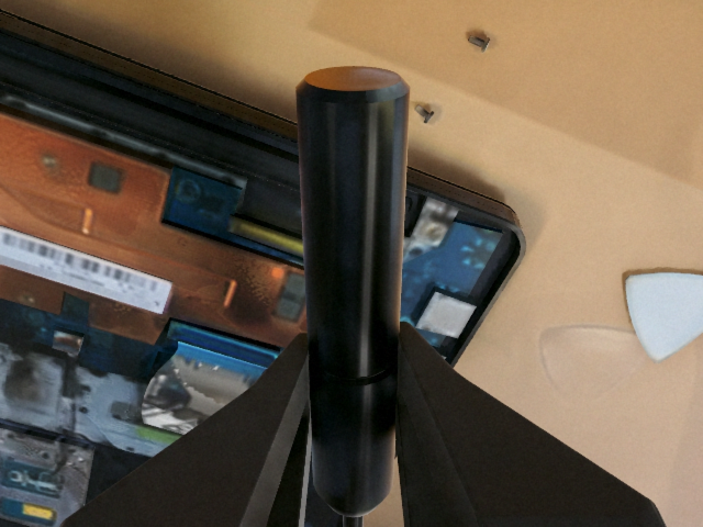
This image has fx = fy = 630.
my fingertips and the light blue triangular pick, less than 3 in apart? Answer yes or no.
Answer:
no
